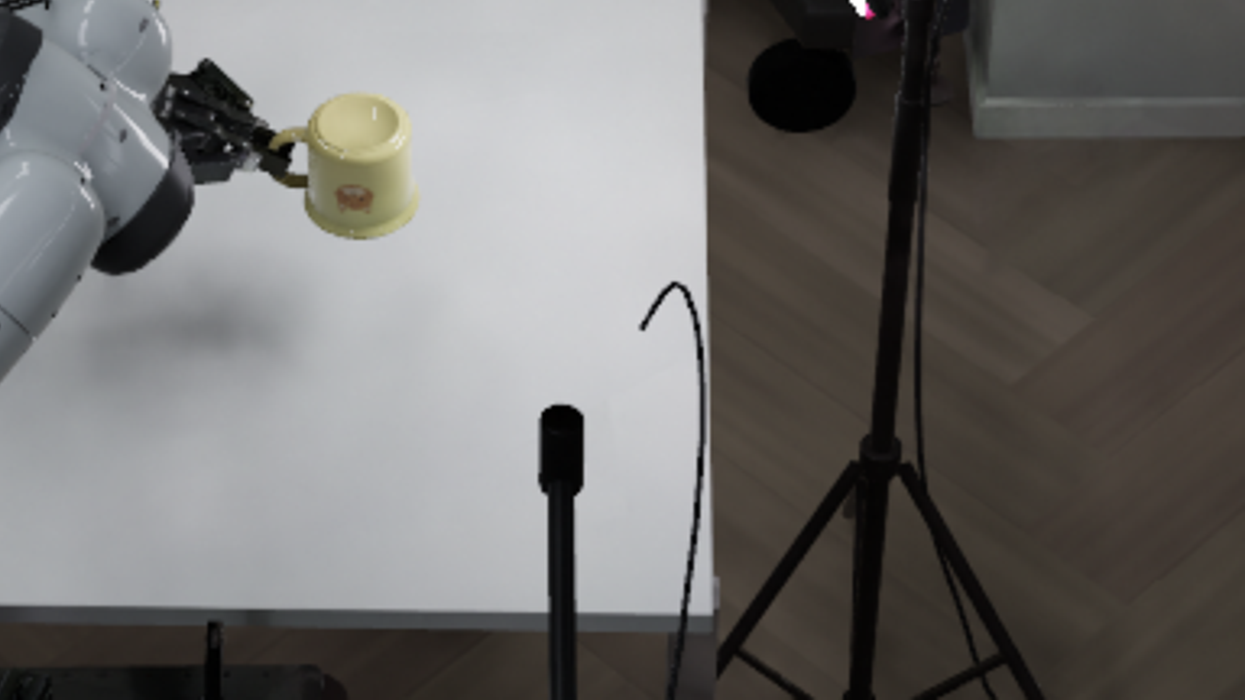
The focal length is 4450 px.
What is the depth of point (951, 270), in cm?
478.8
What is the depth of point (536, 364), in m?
3.698
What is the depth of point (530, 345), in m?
3.714
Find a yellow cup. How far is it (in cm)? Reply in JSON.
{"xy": [351, 137], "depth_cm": 361.6}
